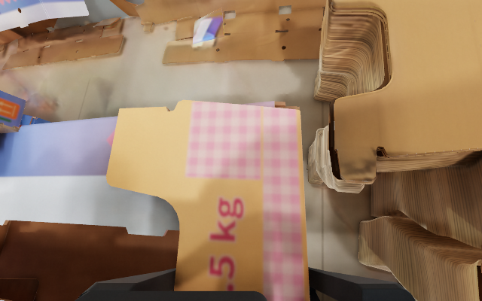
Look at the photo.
### Do we move right or left to line up with the spot at <8, 275>? Answer in a sentence.
For alignment with the spot at <8, 275>, the direction of travel is left.

### Do we move right or left to line up with the spot at <468, 256>? Answer in a sentence.
For alignment with the spot at <468, 256>, the direction of travel is right.

### Do we move right or left to line up with the spot at <321, 152>? Answer in a sentence.
For alignment with the spot at <321, 152>, the direction of travel is right.

### Compute the up-down displacement of the spot at <8, 275> from the gripper's pointing axis in the gripper frame. Answer in metres. No need to be exact. Answer in a sentence.
For the arm to point straight at the spot at <8, 275>, its up/down shift in the gripper's own frame is 0.07 metres down.

